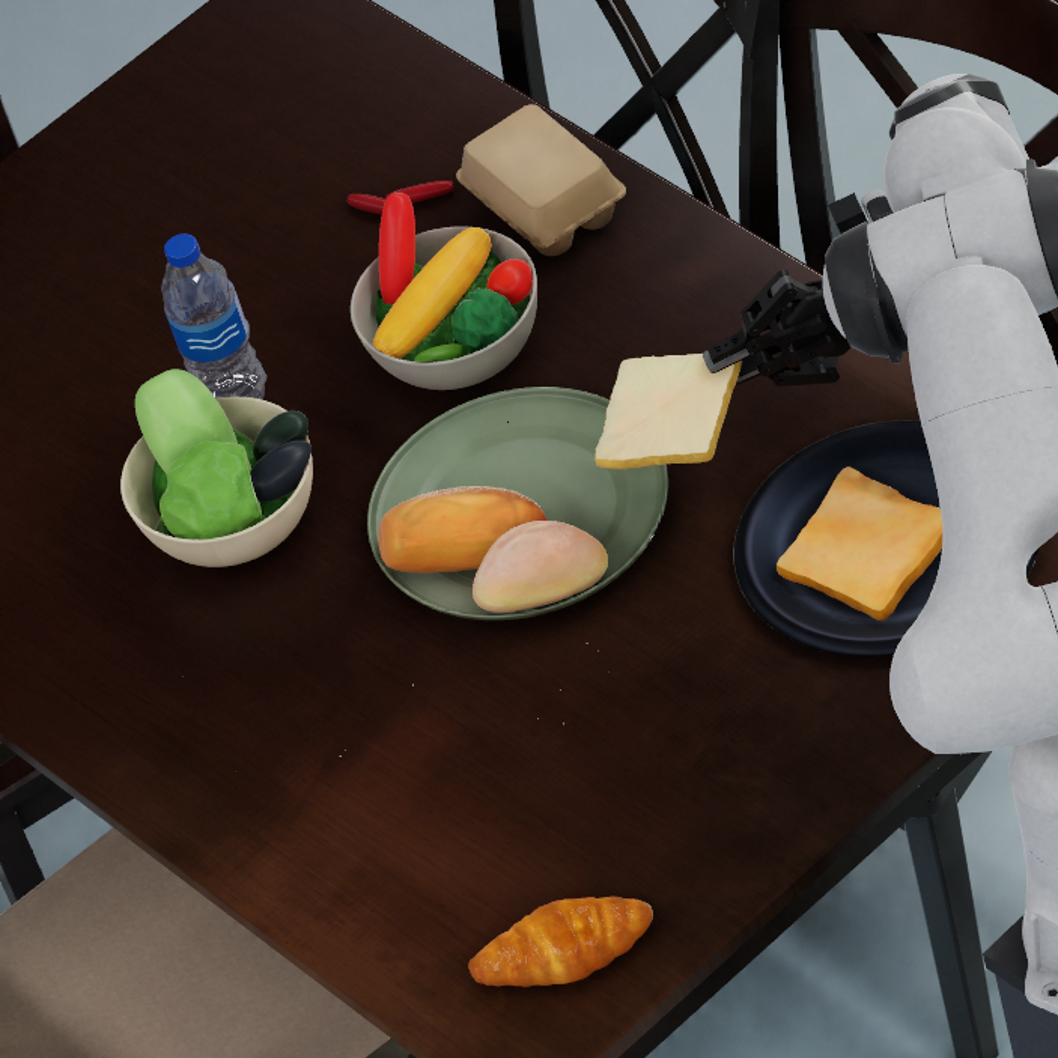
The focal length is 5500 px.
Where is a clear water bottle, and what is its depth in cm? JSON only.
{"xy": [212, 300], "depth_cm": 477.2}
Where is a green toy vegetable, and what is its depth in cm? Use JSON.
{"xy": [224, 492], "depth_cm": 471.3}
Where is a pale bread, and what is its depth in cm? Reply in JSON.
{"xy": [565, 554], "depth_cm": 465.0}
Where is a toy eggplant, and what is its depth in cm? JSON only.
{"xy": [273, 467], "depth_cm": 473.7}
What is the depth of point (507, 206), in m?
4.94
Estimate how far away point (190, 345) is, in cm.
480.6
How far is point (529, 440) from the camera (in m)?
4.81
